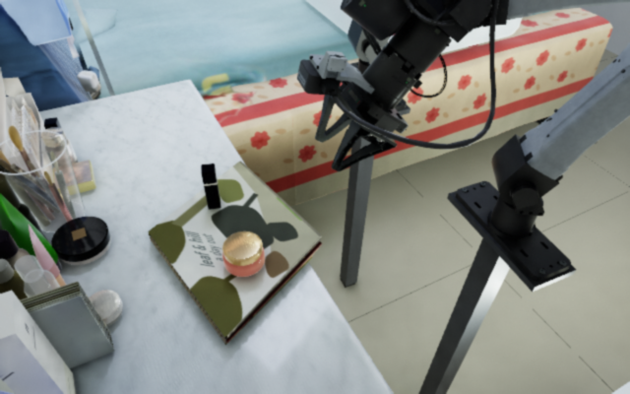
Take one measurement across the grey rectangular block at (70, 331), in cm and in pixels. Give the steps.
Physical size: about 5.5 cm
Endpoints: (51, 344), (94, 317)
Apparent size = sqrt((94 - 51)^2 + (344 - 317)^2) = 51 px
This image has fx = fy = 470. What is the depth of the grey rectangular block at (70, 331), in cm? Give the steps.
Depth = focal length * physical size / apparent size = 470 * 5.5 / 51 = 50.7 cm
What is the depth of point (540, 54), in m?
1.74
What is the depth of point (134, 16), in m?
1.71
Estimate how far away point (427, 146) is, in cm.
46.0
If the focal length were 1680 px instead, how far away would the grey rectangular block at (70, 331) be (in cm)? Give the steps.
Depth = focal length * physical size / apparent size = 1680 * 5.5 / 51 = 181.2 cm
